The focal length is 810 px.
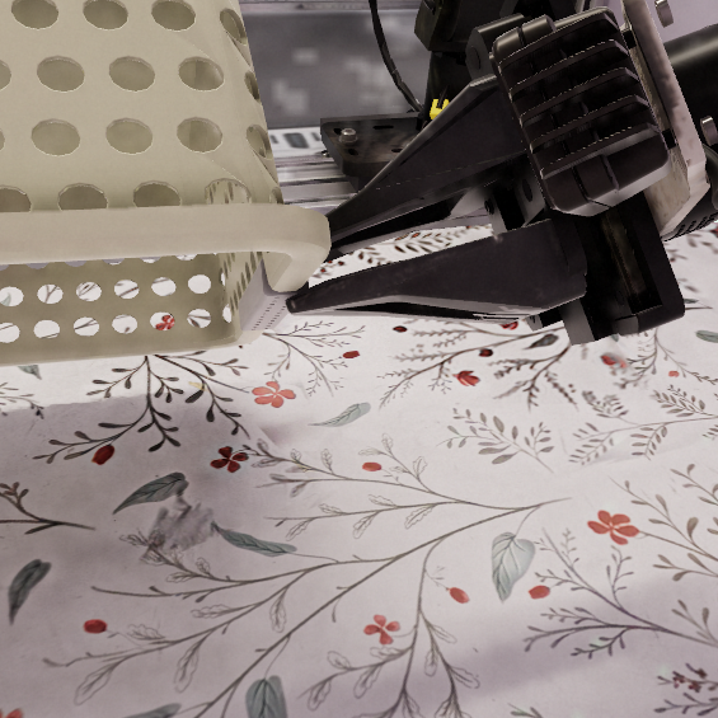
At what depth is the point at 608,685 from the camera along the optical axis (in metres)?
0.279

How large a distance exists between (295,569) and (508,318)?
128mm

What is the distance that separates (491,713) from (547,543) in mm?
80

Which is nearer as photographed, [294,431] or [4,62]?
[4,62]

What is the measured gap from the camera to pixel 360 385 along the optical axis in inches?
15.59

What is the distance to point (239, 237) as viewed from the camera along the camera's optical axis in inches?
7.02

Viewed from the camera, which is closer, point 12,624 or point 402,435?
point 12,624

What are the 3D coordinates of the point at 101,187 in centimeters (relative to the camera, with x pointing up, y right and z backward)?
(3.9, -5.8, -18.1)

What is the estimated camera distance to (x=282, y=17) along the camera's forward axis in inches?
33.82

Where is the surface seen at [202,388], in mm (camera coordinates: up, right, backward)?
(-14, -75, -387)

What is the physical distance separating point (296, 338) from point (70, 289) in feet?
0.394

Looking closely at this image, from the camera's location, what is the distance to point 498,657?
0.284 metres

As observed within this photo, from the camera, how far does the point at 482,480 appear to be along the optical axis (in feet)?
1.152

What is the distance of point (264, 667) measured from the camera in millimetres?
275

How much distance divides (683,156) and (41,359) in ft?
0.905

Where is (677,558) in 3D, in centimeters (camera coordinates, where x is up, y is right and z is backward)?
(-8.1, 12.9, -32.5)

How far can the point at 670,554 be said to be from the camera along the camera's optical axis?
326 millimetres

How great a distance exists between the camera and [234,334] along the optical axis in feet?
1.143

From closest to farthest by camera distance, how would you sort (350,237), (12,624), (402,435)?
(350,237)
(12,624)
(402,435)

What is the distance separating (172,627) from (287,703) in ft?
0.166

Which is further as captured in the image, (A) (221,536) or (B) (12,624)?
(A) (221,536)

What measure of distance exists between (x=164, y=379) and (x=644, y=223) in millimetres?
248

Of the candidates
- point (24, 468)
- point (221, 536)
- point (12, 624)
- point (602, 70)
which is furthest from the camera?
point (24, 468)
